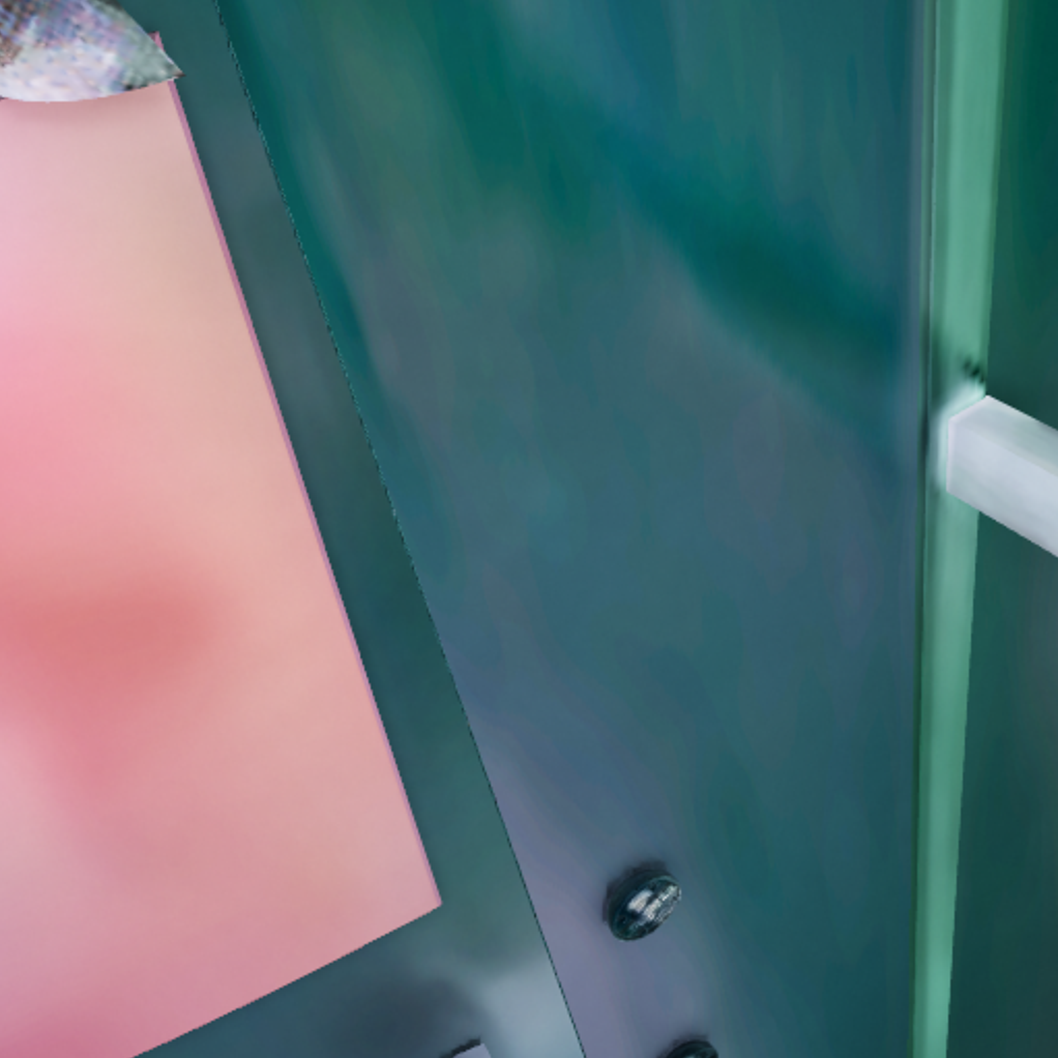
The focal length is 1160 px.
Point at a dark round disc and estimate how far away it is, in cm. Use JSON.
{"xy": [638, 893], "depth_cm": 94.3}
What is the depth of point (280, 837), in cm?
73.3
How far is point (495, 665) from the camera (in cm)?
76.1
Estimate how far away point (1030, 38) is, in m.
0.722
